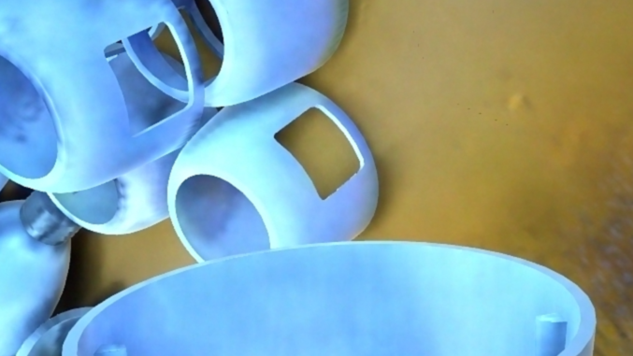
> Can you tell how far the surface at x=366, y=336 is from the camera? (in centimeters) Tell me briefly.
Looking through the camera, the surface at x=366, y=336 is about 15.0 centimeters away.
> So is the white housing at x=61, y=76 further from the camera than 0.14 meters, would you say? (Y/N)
Y
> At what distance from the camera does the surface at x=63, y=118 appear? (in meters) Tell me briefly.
The estimated depth of the surface at x=63, y=118 from the camera is 0.242 meters.
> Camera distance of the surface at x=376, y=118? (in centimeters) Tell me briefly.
The camera sees the surface at x=376, y=118 at a depth of 30.2 centimeters.
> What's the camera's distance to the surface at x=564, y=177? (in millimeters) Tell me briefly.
The estimated depth of the surface at x=564, y=177 from the camera is 273 millimeters.
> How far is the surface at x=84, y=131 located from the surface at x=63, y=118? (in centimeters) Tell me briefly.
The surface at x=63, y=118 lies at a distance from the surface at x=84, y=131 of about 0.7 centimeters.
